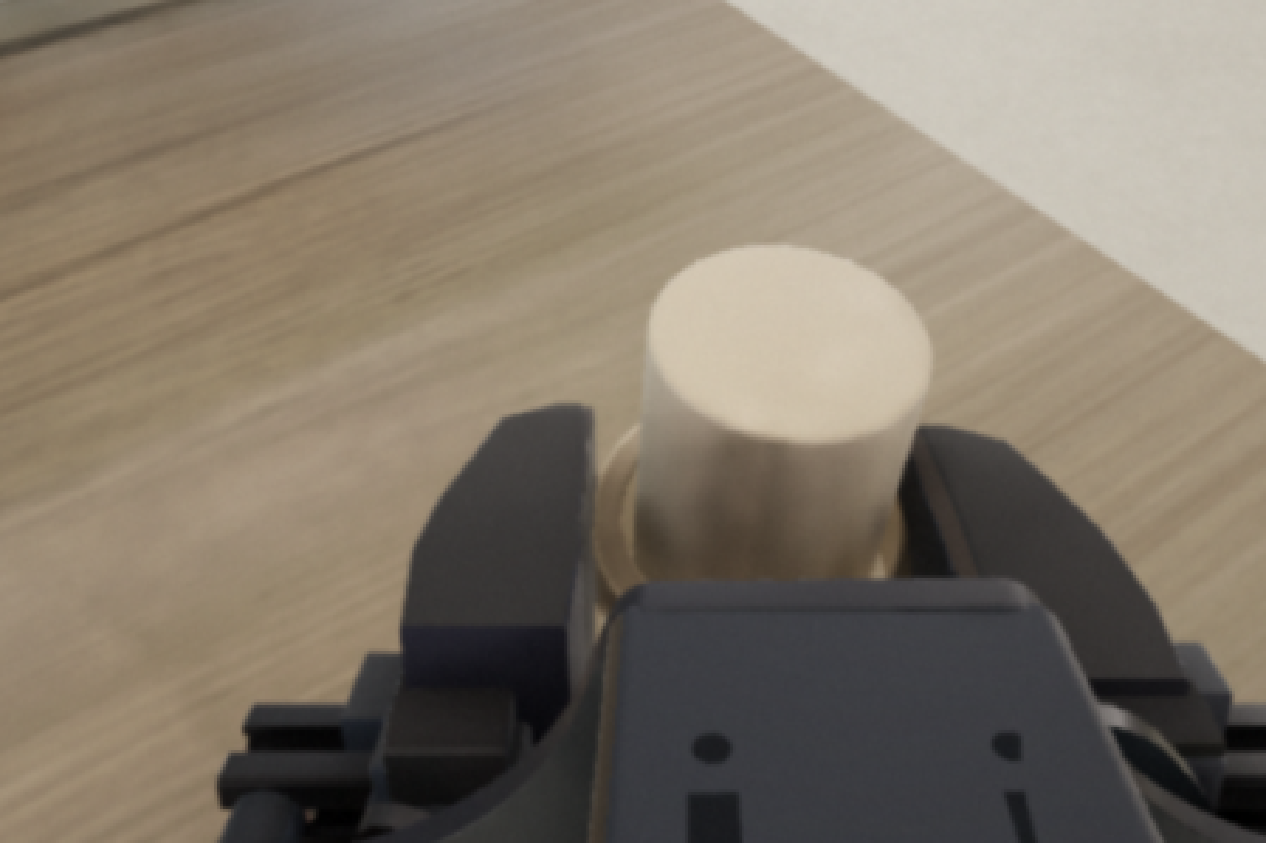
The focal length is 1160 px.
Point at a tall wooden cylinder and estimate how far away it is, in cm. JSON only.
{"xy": [731, 449], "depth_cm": 11.1}
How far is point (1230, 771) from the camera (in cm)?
10.0
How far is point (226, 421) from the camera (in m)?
0.232
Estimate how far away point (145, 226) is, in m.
0.278
